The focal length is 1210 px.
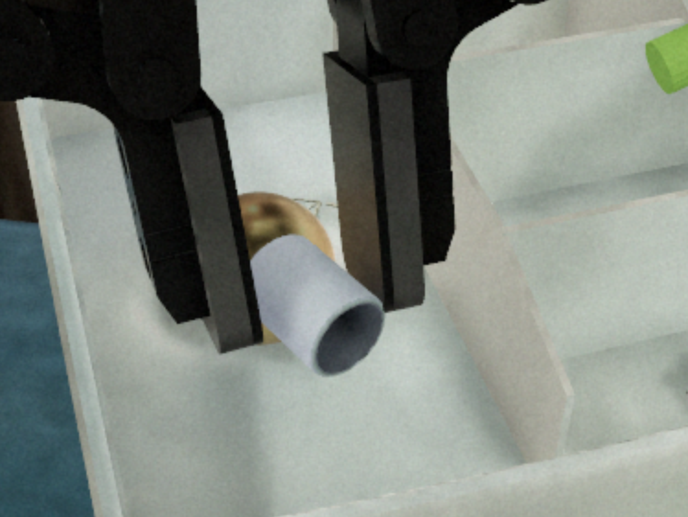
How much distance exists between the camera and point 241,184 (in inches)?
11.58

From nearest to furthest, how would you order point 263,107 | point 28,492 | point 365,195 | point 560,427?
point 365,195 < point 560,427 < point 263,107 < point 28,492

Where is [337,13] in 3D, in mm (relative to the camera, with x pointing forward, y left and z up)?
(182, 1, 37)

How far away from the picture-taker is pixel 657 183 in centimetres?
29.6

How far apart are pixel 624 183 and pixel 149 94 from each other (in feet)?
0.548

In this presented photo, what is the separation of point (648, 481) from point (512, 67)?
102mm

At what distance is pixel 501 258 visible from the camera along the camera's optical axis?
224 mm

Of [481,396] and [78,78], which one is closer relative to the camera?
[78,78]

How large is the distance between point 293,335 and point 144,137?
0.037 metres

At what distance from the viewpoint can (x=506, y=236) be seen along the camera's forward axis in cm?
22.2

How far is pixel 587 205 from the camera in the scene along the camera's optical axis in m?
0.289

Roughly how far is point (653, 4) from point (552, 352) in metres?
0.112

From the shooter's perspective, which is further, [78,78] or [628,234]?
[628,234]

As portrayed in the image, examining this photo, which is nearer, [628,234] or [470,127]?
[628,234]

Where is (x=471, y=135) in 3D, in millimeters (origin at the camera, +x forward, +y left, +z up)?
(274, -29, 28)

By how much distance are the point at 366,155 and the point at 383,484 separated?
0.258 ft

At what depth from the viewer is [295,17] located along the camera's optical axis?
305mm

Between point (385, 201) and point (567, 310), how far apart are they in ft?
0.259

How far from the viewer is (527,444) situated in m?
0.230

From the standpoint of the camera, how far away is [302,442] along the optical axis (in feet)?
0.775

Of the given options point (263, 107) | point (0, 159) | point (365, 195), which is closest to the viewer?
point (365, 195)

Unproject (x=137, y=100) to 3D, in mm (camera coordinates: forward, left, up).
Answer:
(159, 27, 21)

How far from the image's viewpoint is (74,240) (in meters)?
0.279
